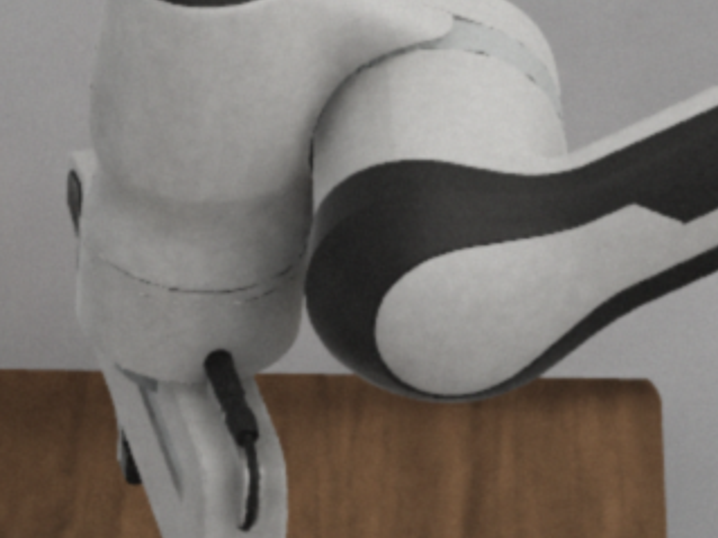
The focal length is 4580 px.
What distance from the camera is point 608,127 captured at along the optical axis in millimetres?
2297

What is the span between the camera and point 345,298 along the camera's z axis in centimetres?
164.4

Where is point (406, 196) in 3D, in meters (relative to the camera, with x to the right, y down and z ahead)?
(0.017, -0.026, 1.630)

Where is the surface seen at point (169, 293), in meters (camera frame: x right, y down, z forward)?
(-0.071, 0.009, 1.734)

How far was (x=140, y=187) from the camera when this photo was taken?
1710 millimetres

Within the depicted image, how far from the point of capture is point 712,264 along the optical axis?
1654mm

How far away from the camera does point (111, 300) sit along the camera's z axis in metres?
1.751

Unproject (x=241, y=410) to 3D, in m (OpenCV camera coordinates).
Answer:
(-0.044, 0.053, 1.727)

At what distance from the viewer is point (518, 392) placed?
2389 millimetres

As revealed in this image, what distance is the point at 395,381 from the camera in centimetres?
165.6

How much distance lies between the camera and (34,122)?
2.304 m

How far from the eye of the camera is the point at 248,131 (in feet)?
5.547
